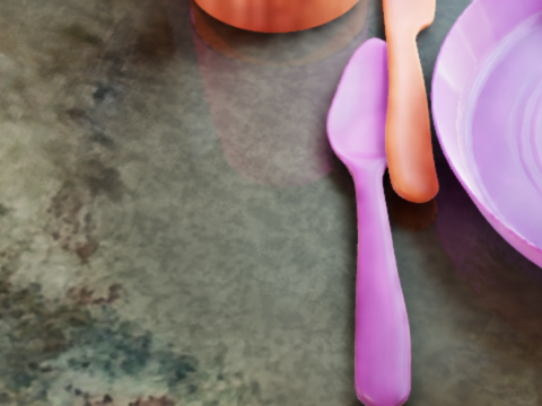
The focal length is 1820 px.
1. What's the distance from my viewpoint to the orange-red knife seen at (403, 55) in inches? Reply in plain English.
The distance between the camera and the orange-red knife seen at (403, 55) comes out to 27.3 inches.
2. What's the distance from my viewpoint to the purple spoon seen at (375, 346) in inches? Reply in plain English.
The distance between the camera and the purple spoon seen at (375, 346) comes out to 23.7 inches.
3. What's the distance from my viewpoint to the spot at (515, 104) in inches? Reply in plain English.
The distance between the camera and the spot at (515, 104) comes out to 26.8 inches.
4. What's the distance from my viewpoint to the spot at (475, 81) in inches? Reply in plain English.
The distance between the camera and the spot at (475, 81) comes out to 27.1 inches.
